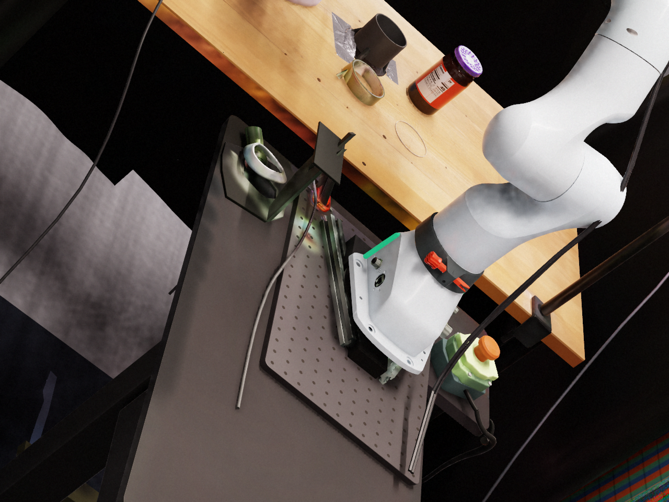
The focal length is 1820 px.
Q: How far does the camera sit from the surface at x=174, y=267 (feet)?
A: 13.4
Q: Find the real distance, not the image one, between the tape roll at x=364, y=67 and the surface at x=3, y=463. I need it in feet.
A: 3.2
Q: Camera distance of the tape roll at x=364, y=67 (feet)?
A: 10.6
